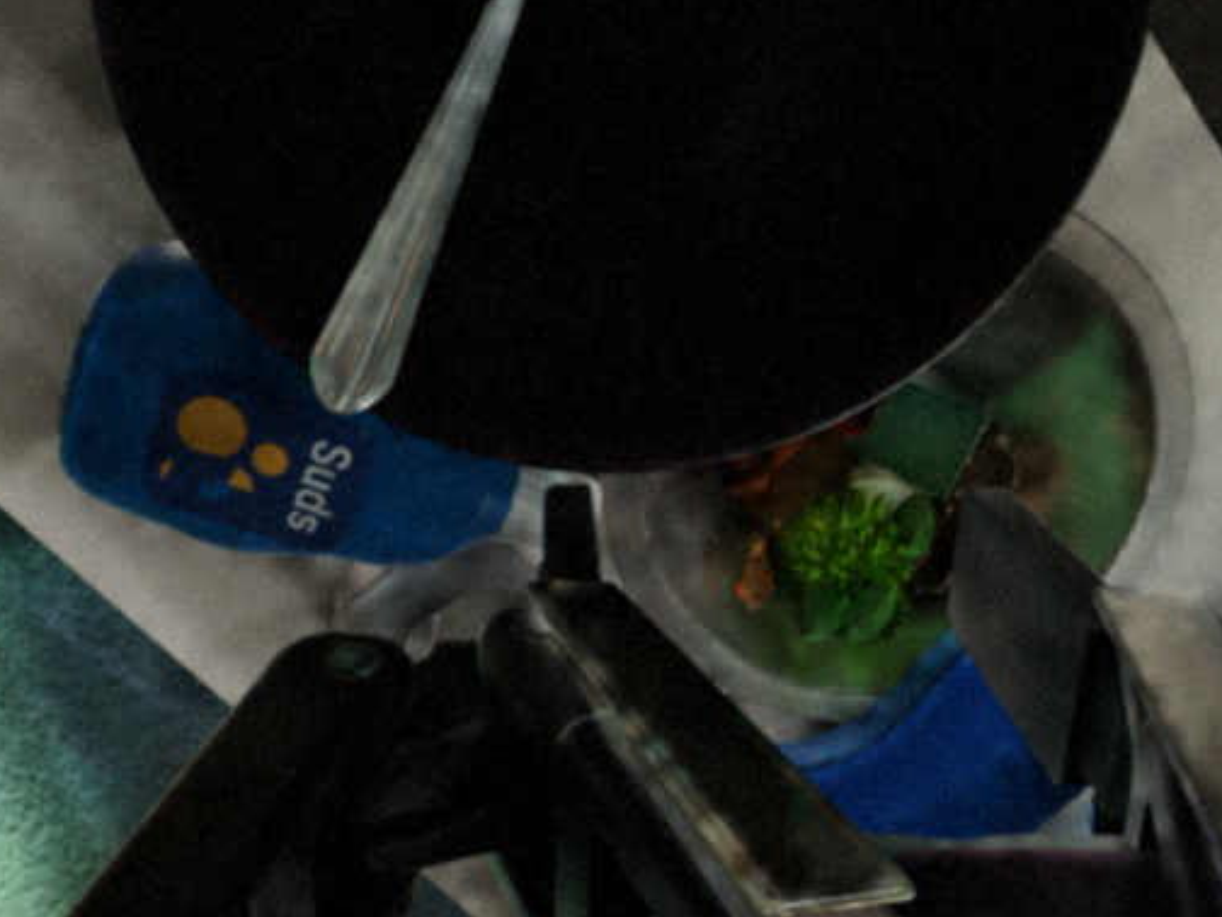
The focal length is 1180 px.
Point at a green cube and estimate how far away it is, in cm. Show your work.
Position in the image: (922, 428)
Opposite edges: (880, 407), (972, 452)
Size in pixels = √((972 - 880)² + (452 - 407)²) = 102 px
Actual size ≈ 3.0 cm
Depth = focal length · actual size / size in pixels = 1180 · 3.0 / 102 = 34.7 cm
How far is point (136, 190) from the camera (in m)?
0.284
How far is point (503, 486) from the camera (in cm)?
27.9
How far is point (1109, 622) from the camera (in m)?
0.115
